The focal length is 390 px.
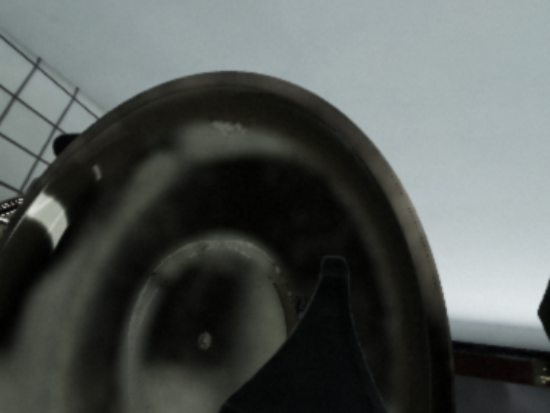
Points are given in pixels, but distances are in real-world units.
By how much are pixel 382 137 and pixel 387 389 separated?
1.154 ft

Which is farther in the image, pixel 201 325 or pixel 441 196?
pixel 441 196

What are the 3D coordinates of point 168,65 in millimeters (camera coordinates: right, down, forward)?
(-101, -138, 384)

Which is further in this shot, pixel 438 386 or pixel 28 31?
pixel 28 31

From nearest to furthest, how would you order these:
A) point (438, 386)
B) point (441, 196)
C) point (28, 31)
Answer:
1. point (438, 386)
2. point (28, 31)
3. point (441, 196)

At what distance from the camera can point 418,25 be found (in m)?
0.282

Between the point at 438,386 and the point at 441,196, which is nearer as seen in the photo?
the point at 438,386

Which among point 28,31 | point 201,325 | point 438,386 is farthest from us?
point 28,31

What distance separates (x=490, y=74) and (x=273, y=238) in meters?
0.266

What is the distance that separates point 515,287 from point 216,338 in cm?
104.6

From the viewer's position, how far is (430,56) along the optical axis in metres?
0.308

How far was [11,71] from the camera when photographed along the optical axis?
0.385 m

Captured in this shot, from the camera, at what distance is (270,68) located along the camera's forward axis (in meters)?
0.360

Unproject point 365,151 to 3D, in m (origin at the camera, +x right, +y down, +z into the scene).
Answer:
(0.028, -0.017, 0.117)

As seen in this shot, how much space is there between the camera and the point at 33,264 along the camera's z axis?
213mm

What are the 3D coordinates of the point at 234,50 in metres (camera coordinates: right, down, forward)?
(-0.034, -0.140, 0.346)

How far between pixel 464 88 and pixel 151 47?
0.289 m

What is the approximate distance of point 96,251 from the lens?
21.8cm

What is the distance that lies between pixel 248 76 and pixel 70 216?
12.8cm

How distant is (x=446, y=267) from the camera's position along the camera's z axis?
2.973ft

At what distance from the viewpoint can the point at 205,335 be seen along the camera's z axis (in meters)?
0.178

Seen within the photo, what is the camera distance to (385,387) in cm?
12.5

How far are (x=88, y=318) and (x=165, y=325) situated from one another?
0.045 meters
